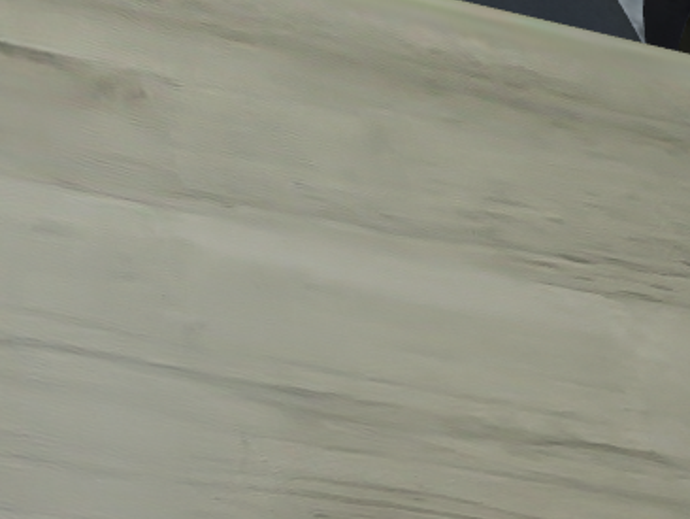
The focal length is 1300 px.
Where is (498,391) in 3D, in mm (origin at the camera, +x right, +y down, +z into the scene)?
(39, 33, 330)

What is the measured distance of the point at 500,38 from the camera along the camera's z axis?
42.9 cm

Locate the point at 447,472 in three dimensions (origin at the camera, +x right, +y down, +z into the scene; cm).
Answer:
(2.4, 5.1, 30.9)

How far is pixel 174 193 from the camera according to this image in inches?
13.49

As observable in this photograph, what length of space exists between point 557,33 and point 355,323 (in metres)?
0.16

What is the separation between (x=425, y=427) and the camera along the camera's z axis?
31.6cm

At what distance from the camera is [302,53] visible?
0.40 metres

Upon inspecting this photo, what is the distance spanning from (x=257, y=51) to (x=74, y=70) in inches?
2.26

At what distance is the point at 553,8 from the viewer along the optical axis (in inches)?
34.31

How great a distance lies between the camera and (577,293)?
36.1 cm

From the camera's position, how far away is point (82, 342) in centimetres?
30.3

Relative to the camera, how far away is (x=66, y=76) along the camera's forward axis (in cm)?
36.0

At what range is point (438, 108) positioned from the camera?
15.62 inches

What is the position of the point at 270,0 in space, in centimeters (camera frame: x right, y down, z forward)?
(-2.3, -8.1, 40.8)
